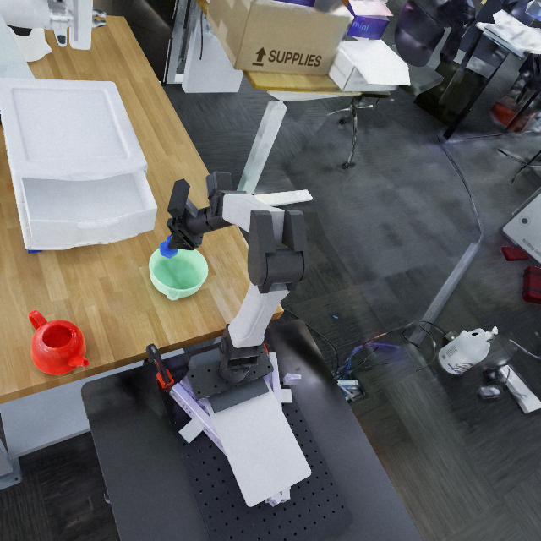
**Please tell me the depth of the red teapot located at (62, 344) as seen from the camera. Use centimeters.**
103.6 centimetres

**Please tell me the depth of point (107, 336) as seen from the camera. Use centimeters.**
108.6 centimetres

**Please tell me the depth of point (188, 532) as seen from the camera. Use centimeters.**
89.4 centimetres

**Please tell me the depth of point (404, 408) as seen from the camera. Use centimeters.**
207.4 centimetres

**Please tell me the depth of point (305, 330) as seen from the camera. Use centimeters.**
126.4 centimetres

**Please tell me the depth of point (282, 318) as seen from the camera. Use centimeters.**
215.7 centimetres

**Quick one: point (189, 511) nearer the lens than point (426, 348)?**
yes

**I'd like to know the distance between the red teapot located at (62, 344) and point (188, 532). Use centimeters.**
49.1 centimetres

